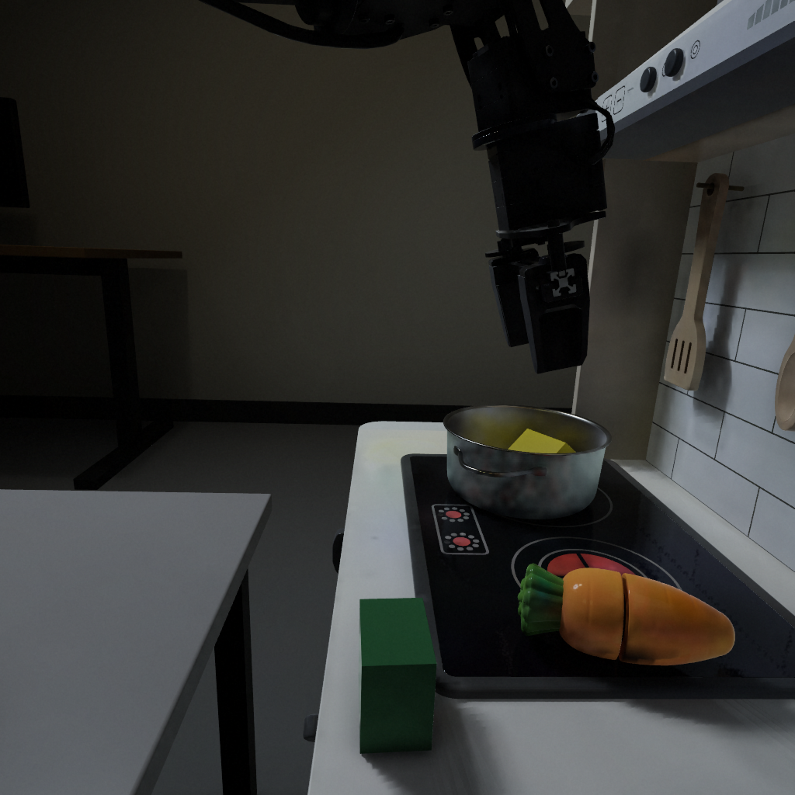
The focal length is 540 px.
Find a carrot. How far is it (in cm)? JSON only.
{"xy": [594, 614], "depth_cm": 22.6}
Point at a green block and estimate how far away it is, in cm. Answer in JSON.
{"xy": [391, 679], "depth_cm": 18.7}
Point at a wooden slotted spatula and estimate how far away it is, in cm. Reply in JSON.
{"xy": [687, 373], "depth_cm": 40.0}
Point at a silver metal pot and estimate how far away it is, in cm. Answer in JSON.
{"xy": [504, 492], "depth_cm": 35.8}
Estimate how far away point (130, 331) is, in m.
1.894
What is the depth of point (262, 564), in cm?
130.9
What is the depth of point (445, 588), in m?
0.288
